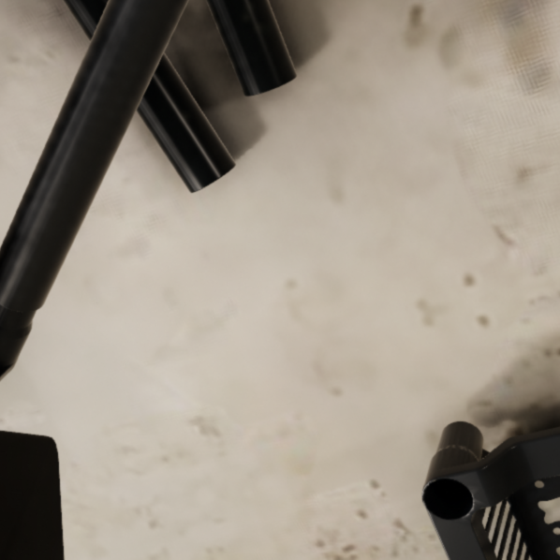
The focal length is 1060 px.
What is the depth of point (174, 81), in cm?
32.8
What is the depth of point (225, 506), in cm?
41.1
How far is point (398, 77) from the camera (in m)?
0.33
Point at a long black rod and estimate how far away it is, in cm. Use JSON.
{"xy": [171, 114], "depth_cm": 32.7}
